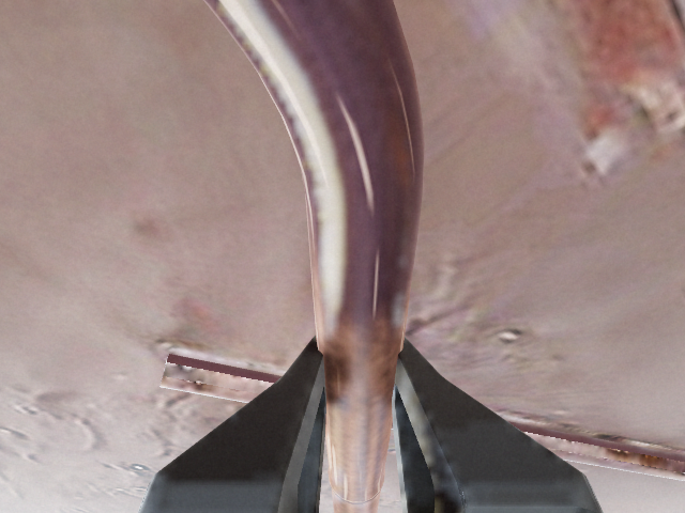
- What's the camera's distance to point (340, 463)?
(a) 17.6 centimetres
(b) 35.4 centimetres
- a
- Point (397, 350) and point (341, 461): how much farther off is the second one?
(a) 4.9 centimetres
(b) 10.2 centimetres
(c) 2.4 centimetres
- a
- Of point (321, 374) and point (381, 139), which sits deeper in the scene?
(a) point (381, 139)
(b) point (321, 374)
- b
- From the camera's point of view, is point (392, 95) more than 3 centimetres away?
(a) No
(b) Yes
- b
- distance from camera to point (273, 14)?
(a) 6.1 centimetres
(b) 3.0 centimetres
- a
